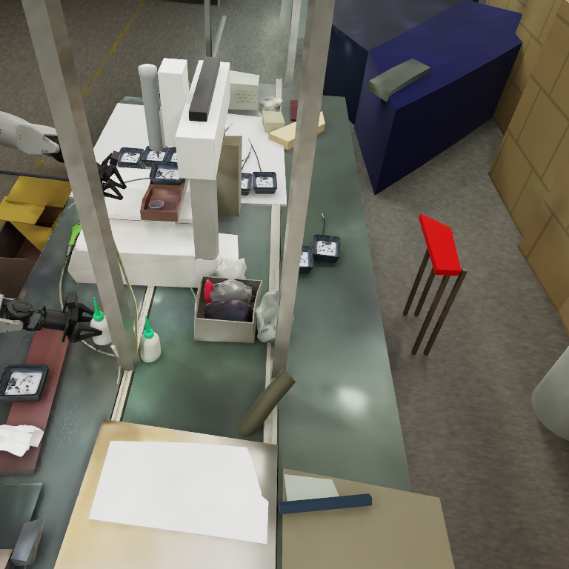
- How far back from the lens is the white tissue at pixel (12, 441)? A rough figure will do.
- 1.3 m.
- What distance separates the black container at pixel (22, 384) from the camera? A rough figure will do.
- 1.4 m.
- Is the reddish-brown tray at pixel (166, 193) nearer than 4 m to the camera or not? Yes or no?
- Yes.
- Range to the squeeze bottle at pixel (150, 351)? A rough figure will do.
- 1.5 m.
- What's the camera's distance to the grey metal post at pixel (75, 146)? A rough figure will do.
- 1.0 m.
